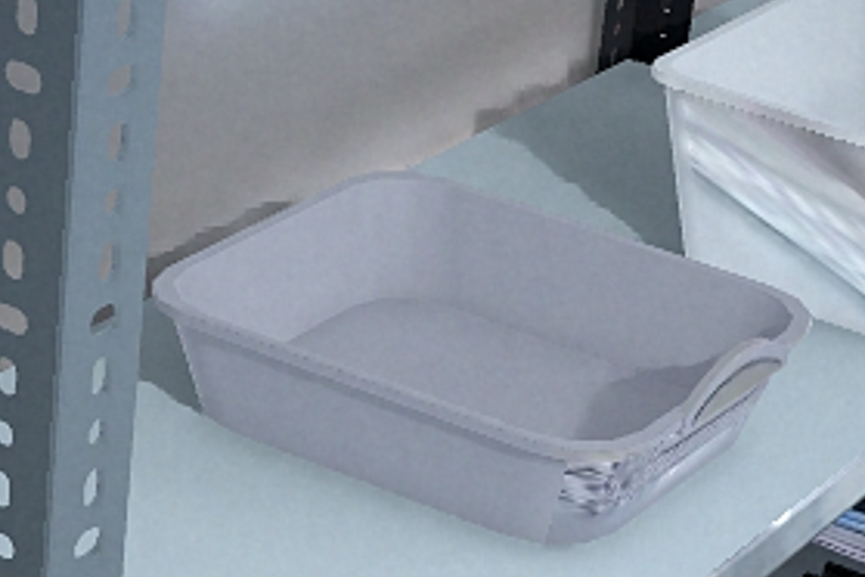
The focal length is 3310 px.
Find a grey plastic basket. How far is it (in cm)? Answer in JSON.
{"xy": [488, 426], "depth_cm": 154.4}
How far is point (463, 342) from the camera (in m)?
1.772
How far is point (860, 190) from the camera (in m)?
1.802
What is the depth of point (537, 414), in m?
1.704
